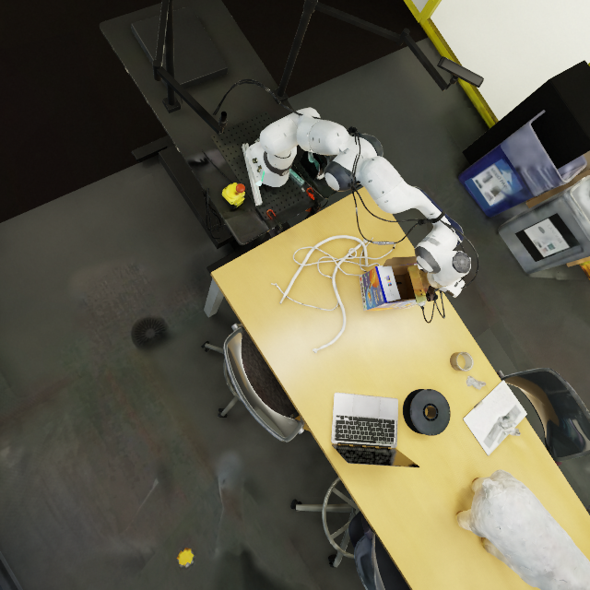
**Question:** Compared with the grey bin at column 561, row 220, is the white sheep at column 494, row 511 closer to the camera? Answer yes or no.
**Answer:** yes

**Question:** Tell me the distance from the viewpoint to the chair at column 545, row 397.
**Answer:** 2.06 m

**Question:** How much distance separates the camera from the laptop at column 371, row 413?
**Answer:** 1.88 m

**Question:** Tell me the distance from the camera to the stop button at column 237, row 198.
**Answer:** 1.85 m

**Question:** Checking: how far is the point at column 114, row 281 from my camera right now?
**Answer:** 2.68 m

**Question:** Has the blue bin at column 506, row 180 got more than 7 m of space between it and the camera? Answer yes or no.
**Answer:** no

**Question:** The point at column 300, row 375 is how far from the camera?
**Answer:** 1.85 m

